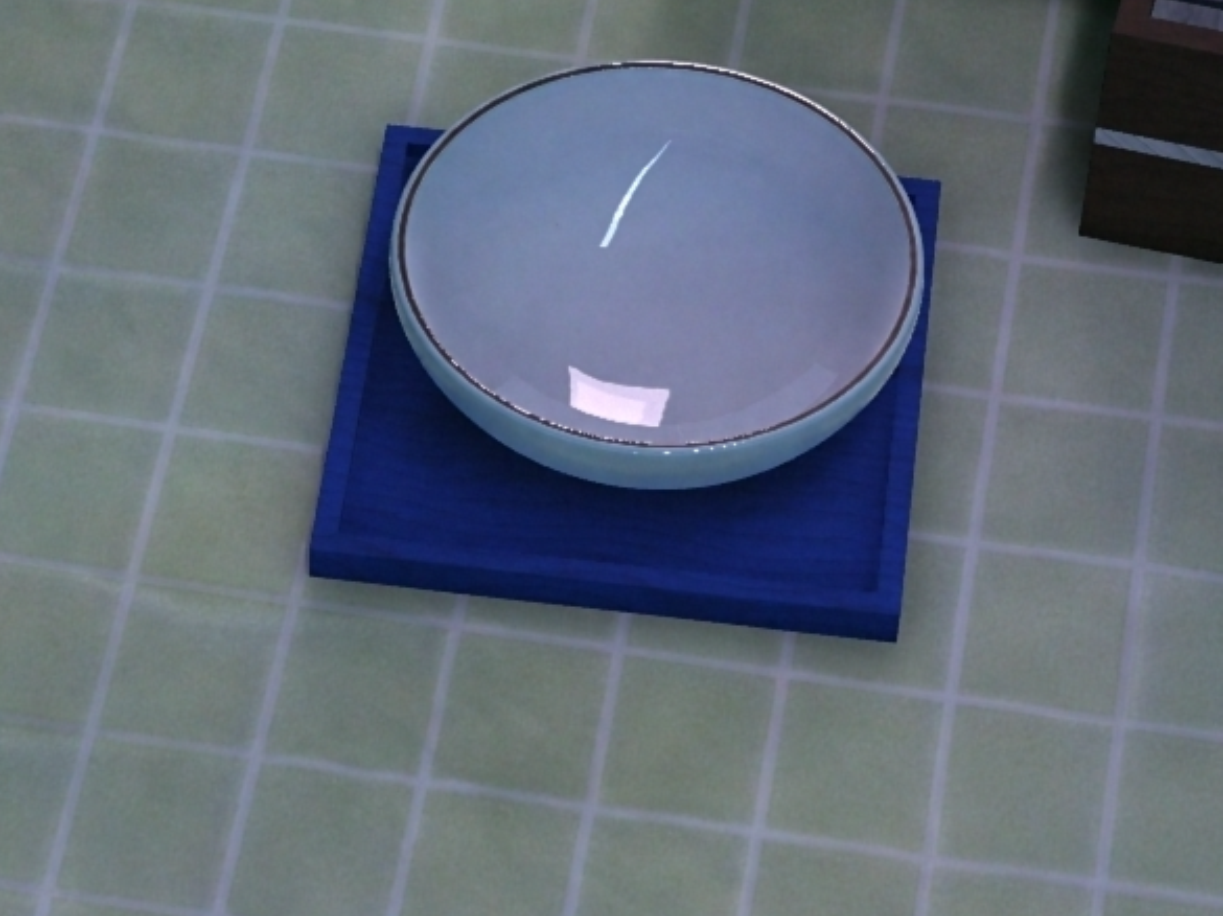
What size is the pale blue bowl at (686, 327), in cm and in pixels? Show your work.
Actual size ~ 12.7 cm
Edge pixels: (390, 275), (924, 275)
Size in pixels = 924 - 390 = 534 px
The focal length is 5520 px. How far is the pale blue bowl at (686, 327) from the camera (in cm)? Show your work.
Depth = focal length * actual size / size in pixels = 5520 * 12.7 / 534 = 131.3 cm
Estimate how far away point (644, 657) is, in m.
1.302
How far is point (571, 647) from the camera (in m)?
1.305
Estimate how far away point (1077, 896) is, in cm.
125.6
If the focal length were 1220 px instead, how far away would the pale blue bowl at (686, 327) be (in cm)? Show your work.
Depth = focal length * actual size / size in pixels = 1220 * 12.7 / 534 = 29.0 cm
